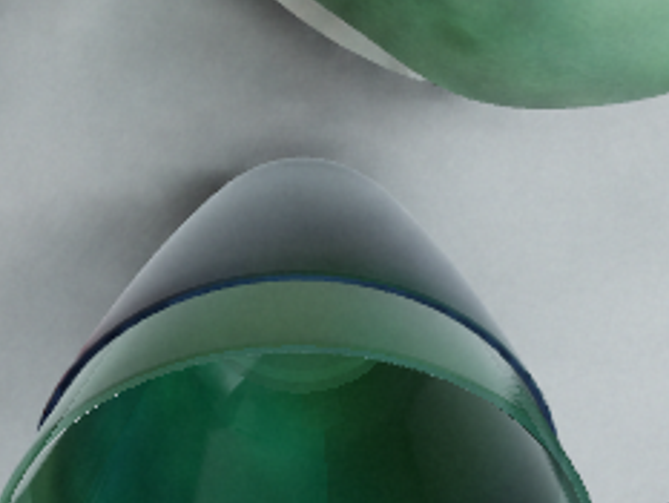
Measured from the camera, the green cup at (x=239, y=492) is 15.3 cm away.
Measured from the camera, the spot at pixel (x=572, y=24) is 8.9 cm away.
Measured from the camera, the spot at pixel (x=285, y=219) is 11.4 cm away.
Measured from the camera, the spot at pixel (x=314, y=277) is 9.5 cm away.
